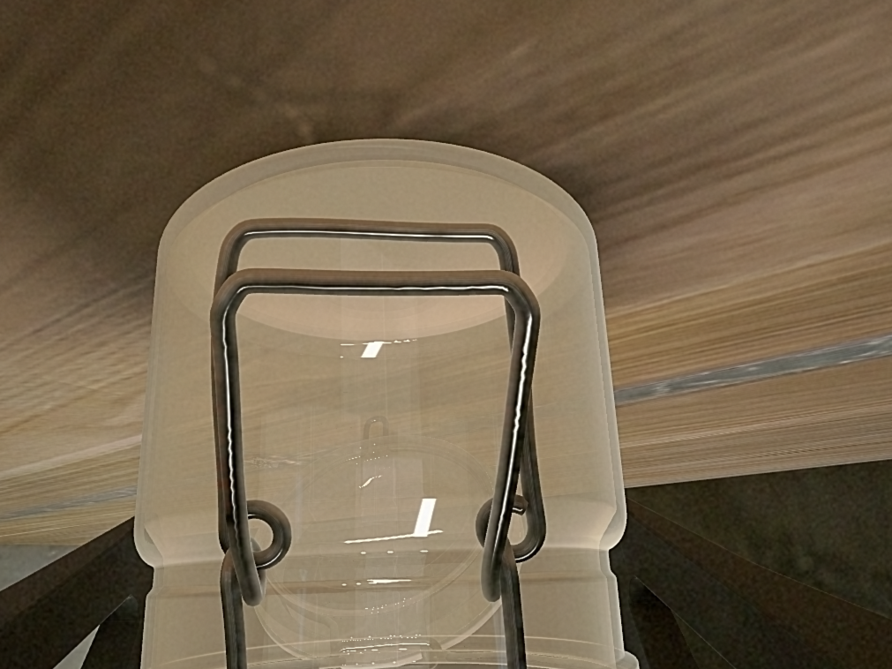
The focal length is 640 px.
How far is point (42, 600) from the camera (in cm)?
7.6
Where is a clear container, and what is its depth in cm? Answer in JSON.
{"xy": [456, 368], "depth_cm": 7.7}
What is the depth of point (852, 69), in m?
0.078
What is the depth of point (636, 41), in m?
0.073
